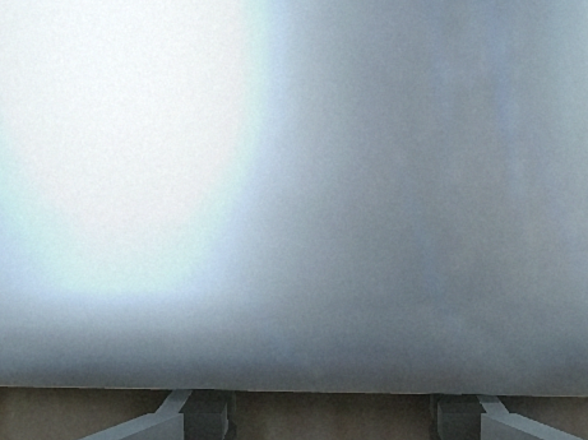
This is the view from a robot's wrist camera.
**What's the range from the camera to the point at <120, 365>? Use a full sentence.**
Measured from the camera, the point at <120, 365> is 122 mm away.

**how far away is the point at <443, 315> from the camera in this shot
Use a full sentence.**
The depth at the point at <443, 315> is 119 mm.

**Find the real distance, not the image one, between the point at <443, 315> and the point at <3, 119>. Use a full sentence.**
A string stretched from the point at <443, 315> to the point at <3, 119> would measure 104 mm.

